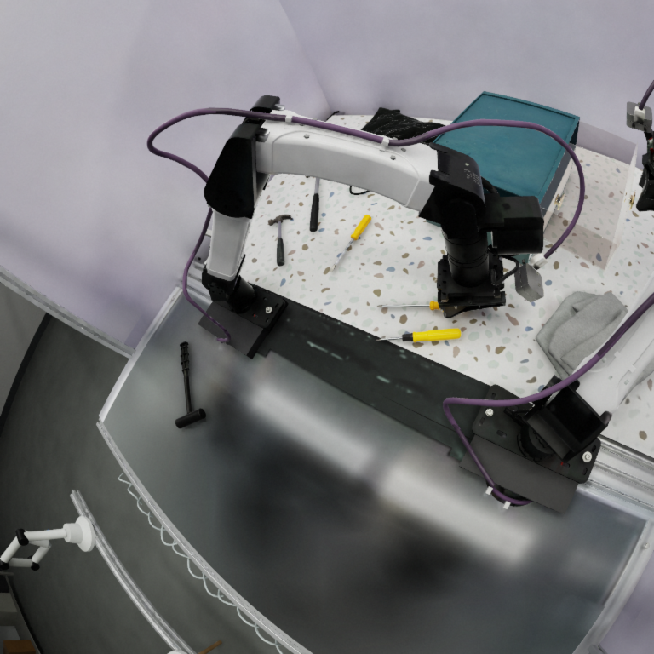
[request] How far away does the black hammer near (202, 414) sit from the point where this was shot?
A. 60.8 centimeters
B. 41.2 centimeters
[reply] A
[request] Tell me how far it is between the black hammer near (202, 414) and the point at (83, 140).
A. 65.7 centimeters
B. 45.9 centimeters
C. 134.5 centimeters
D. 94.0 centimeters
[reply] A
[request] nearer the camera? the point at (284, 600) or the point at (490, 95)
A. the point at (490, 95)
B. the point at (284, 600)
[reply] B
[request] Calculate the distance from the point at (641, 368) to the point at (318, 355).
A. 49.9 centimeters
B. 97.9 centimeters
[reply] A
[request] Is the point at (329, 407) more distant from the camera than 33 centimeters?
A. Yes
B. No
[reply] A
